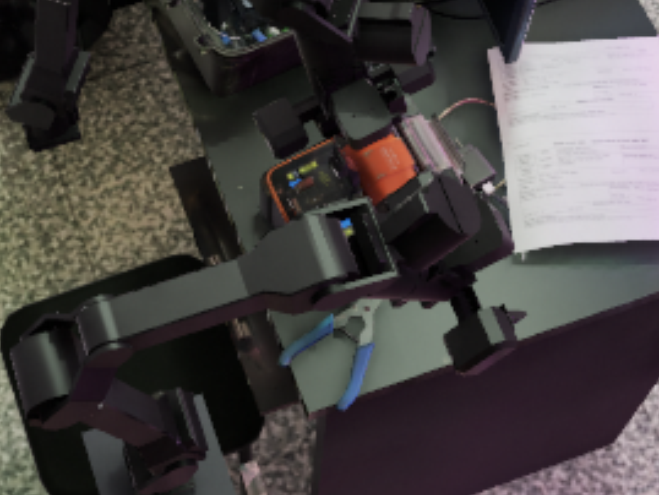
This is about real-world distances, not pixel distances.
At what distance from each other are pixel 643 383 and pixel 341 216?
40.58 inches

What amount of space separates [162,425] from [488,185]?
53.4cm

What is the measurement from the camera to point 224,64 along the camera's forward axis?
1.632 meters

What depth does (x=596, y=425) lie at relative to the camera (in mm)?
2210

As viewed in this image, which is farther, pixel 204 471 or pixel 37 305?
pixel 37 305

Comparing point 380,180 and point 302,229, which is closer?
point 302,229

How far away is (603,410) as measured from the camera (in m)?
2.141

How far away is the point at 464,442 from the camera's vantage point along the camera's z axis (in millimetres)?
2000

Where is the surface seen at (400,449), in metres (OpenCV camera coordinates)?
(0.096, 0.273, 1.908)

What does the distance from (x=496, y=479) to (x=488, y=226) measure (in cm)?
115.1

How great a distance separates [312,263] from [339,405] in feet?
1.505

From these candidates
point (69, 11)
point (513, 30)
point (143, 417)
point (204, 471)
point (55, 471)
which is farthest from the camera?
point (55, 471)

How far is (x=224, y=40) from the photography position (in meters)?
1.745

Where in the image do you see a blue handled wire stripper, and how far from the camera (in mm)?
(290, 356), 1582 mm

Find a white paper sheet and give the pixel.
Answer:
(586,113)

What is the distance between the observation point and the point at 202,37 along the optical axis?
161.2cm

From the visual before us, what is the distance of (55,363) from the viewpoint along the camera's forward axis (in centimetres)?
117.0

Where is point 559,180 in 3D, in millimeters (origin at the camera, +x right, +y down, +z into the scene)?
(271, -80, 1663)

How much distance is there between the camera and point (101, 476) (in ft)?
5.012
